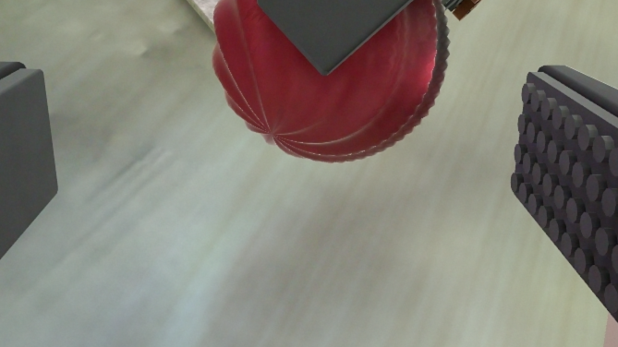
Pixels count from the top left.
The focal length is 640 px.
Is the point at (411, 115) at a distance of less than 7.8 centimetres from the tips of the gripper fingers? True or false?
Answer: true
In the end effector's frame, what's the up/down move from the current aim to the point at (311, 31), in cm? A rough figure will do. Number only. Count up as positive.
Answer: +1
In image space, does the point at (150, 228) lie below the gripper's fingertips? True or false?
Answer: true
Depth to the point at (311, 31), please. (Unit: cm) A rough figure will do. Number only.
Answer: 13
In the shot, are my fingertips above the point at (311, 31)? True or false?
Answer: false
